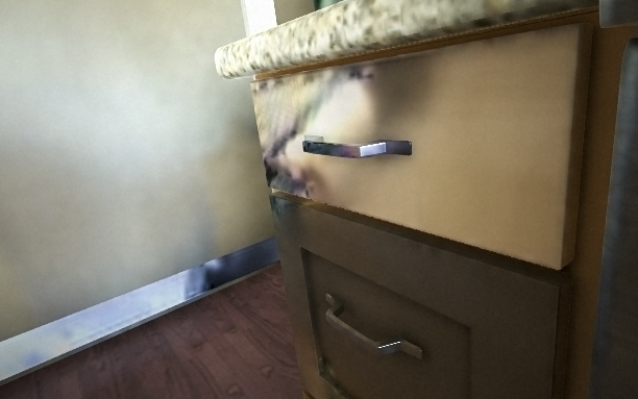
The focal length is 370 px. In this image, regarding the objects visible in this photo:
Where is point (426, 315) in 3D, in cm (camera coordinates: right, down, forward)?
(9.0, 9.7, 31.4)

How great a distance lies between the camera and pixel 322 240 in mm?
397

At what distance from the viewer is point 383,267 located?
0.33m

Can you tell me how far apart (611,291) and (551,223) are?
0.07m

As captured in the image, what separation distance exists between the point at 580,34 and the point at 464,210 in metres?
0.11

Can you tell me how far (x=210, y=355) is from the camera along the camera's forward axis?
132.2 centimetres

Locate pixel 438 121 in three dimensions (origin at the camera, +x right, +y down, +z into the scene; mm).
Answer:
(78, -51, 244)

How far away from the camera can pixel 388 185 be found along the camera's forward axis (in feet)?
0.97

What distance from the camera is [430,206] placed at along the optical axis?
0.27 meters

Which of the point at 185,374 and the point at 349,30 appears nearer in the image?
the point at 349,30

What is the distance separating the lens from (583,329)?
0.23m

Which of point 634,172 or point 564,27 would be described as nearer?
point 634,172

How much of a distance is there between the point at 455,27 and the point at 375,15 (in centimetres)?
5.7

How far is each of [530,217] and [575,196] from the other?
0.03m

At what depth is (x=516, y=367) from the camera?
0.817 feet

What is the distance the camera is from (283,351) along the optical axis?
4.254 feet

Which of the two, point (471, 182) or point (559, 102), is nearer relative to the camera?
point (559, 102)

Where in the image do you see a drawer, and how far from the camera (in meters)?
(347, 128), 0.316 meters
